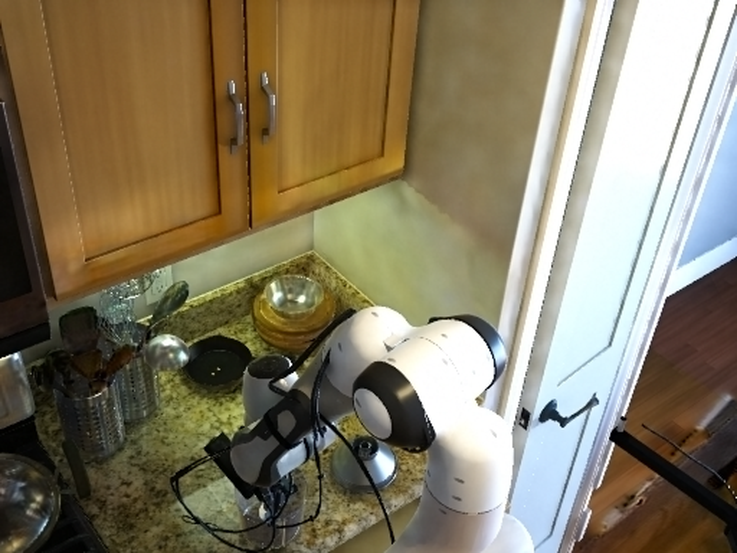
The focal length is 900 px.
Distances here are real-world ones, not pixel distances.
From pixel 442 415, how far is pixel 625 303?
1.075 metres

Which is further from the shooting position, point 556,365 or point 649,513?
point 649,513

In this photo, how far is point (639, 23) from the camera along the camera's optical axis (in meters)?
1.422

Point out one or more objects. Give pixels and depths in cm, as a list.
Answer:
- cabinet door (323, 130): 160.2 cm
- small bowl (301, 294): 212.0 cm
- cooking spoon (172, 306): 183.4 cm

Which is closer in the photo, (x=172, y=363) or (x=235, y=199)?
(x=235, y=199)

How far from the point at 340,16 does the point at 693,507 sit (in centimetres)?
219.2

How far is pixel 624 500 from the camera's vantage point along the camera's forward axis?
116.38 inches

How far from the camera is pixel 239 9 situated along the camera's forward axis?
1.348 m

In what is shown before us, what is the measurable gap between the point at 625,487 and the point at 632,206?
1507 millimetres

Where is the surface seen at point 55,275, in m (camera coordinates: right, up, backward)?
(-0.487, 0.001, -1.393)

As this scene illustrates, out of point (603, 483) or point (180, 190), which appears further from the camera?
point (603, 483)

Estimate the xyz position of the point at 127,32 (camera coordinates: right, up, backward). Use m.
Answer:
(-0.339, 0.343, -1.261)

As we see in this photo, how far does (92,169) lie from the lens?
134.3 cm

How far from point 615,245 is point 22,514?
123.7 cm

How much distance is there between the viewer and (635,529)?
286.9 centimetres

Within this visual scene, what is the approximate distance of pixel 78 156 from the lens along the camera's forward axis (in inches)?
51.82

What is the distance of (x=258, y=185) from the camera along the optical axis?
5.126 ft

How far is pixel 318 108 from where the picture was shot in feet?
5.145
